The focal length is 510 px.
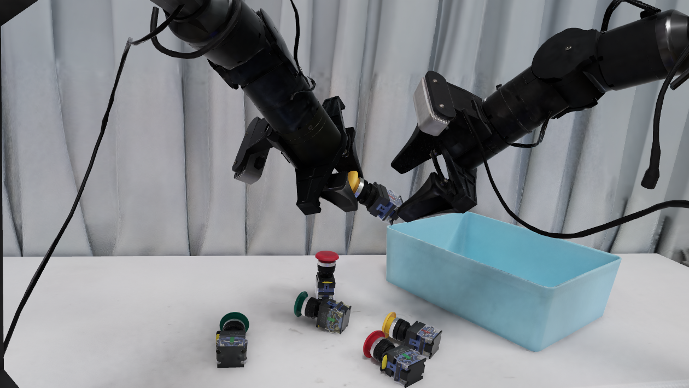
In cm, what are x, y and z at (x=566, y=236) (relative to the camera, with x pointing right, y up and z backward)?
(20.7, -3.9, -47.4)

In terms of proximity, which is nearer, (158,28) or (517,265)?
(158,28)

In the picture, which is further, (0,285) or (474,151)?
(474,151)

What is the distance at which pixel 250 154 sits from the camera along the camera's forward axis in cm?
57.0

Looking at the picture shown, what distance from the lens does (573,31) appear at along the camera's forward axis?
0.489m

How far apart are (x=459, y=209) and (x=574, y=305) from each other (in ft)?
1.119

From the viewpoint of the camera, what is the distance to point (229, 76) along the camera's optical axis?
467 mm

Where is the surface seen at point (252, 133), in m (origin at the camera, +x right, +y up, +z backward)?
(-0.105, 0.069, -0.583)

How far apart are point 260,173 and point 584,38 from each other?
1.163ft

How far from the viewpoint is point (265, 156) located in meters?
0.588

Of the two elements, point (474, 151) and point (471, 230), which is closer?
point (474, 151)

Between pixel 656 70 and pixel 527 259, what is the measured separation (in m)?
0.565

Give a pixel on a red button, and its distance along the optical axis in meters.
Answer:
(400,369), 0.613 meters

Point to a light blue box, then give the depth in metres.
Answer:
(541, 299), 0.686 metres

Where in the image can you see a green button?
[335,320]

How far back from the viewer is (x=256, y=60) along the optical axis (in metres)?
0.463

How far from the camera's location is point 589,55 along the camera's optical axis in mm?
463

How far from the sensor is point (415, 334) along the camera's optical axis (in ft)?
2.231

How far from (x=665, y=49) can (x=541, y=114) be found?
0.393 ft

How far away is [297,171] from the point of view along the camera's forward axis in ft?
1.852
